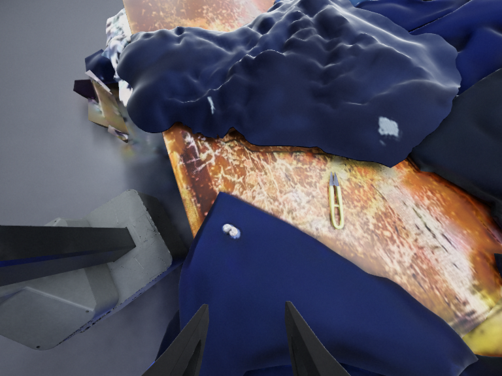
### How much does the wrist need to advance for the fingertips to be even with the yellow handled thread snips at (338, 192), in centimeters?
18.7 cm.

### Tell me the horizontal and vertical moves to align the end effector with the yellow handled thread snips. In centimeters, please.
Right 16.4 cm, up 3.3 cm.

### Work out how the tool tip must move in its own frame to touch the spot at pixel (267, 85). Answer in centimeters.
Right 3.2 cm, up 22.3 cm, forward 21.9 cm.

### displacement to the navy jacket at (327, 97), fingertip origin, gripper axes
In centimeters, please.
Right 13.9 cm, up 20.1 cm, forward 21.1 cm.

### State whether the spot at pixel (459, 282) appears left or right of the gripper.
Right.

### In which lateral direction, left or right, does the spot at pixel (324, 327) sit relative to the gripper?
Right.

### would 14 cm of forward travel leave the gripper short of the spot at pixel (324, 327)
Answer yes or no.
No.

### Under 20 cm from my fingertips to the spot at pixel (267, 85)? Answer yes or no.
No.

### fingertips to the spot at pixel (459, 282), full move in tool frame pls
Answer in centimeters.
Right 33.3 cm, down 10.0 cm, forward 12.3 cm.

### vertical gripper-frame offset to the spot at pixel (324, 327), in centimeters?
Down 12.1 cm.

